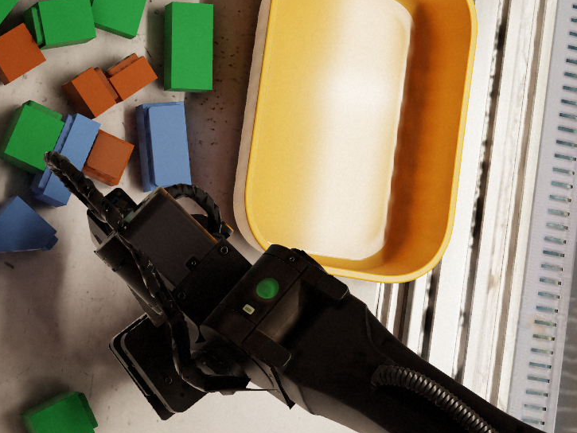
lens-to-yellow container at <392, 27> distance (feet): 5
